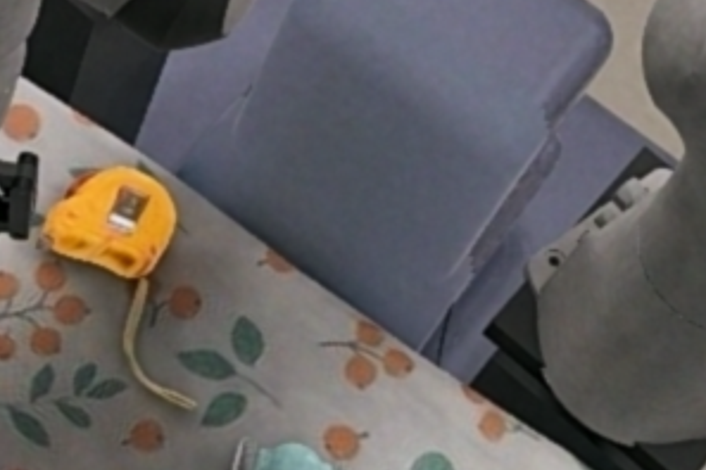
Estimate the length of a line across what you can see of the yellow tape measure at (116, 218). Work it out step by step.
True span ≈ 7.2 cm
Opposite edges: (63, 201), (170, 235)
Span in the image = √((170 − 63)² + (235 − 201)²) = 112 px
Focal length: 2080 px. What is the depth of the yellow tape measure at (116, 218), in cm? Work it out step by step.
Depth = focal length × true span / span in the image = 2080 × 7.2 / 112 = 133.7 cm
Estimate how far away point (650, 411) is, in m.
1.359
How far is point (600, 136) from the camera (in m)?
2.021
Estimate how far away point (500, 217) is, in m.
1.696
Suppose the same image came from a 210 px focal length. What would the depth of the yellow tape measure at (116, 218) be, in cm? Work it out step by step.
Depth = focal length × true span / span in the image = 210 × 7.2 / 112 = 13.5 cm
